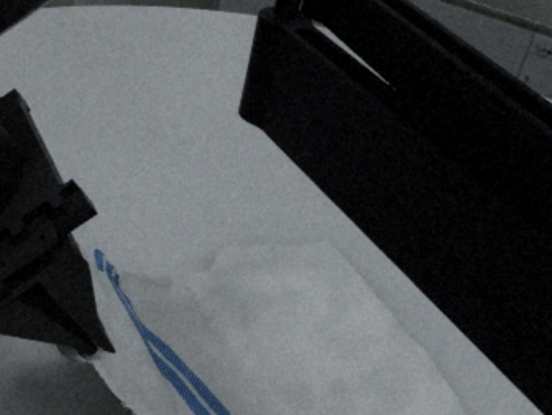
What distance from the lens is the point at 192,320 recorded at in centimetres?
50.6

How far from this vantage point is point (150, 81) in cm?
82.8

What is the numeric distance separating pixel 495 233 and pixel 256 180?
1.414ft

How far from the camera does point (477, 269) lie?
0.294 m

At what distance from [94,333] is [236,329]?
0.445 feet

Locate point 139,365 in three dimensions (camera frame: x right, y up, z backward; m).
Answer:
(-0.067, -0.078, -0.418)

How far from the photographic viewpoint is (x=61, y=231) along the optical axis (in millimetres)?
348

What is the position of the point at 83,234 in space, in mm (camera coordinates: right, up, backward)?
(-136, -19, -595)

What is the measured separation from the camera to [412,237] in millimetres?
324

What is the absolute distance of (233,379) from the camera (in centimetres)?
47.1

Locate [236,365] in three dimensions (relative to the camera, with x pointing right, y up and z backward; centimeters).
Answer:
(-2.3, -9.0, -48.9)

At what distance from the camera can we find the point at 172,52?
90.0 centimetres

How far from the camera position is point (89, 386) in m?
0.475

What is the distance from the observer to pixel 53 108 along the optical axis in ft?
2.443
